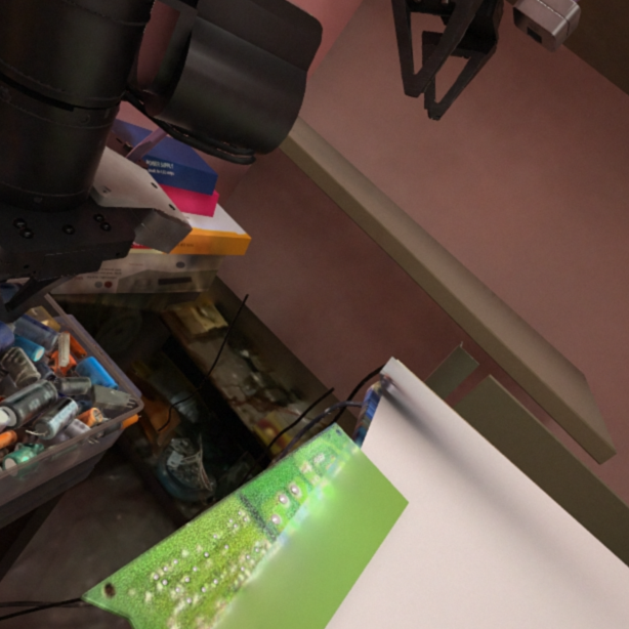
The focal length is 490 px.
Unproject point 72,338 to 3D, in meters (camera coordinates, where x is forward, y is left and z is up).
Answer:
(0.318, 0.158, -0.016)

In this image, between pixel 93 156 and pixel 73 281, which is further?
pixel 73 281

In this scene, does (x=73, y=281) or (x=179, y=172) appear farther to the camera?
(x=179, y=172)

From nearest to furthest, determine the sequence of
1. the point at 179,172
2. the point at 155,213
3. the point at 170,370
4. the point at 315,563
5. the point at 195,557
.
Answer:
the point at 195,557, the point at 315,563, the point at 155,213, the point at 179,172, the point at 170,370

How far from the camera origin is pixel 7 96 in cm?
18.7

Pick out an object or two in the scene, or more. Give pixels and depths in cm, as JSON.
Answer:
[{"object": "green circuit board", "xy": [265, 529], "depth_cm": 21.2}]

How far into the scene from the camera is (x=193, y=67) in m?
0.201

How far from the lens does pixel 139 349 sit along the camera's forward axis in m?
1.109

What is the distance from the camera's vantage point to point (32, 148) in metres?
0.202

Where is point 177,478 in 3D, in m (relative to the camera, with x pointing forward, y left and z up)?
(1.013, 0.284, -0.341)

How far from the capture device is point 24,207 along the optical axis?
0.724ft

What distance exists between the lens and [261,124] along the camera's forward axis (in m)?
0.231

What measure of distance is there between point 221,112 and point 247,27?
0.117ft

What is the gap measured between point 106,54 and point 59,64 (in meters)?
0.017

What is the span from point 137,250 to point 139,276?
80 mm

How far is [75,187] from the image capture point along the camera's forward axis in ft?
0.748

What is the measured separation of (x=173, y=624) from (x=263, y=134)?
0.670ft

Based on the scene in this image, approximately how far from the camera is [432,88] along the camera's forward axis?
46.5 centimetres
